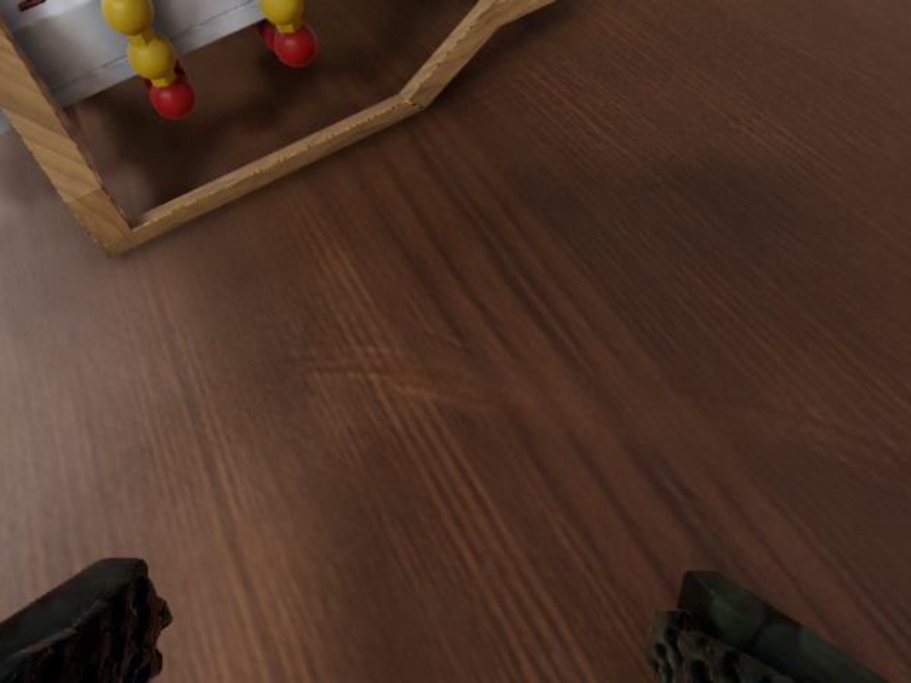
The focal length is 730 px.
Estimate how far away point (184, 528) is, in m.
0.164
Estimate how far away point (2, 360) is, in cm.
20.6
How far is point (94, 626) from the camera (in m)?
0.073
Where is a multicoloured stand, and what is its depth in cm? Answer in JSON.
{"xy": [124, 16], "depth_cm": 18.8}
